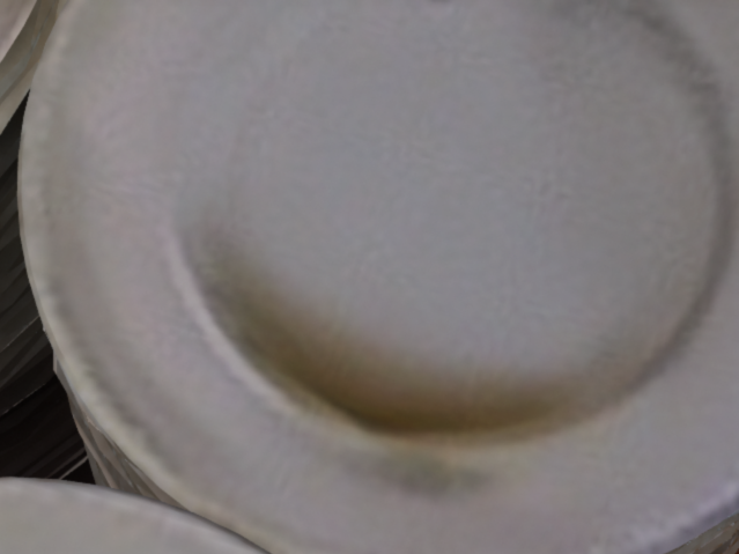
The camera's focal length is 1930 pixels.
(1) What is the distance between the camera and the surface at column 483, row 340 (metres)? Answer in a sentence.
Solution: From the lens, the surface at column 483, row 340 is about 0.513 m away.
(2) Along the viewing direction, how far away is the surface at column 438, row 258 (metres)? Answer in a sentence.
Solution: The distance between the camera and the surface at column 438, row 258 comes out to 0.522 m.
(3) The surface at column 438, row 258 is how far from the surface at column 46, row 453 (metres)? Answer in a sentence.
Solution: Taking depth into account, the surface at column 46, row 453 and the surface at column 438, row 258 are 0.274 m apart.
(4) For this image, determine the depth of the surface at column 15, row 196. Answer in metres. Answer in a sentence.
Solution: The surface at column 15, row 196 sits 0.586 m from the camera.
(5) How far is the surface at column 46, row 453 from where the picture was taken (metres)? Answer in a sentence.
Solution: Relative to the camera, the surface at column 46, row 453 sits at a depth of 0.744 m.
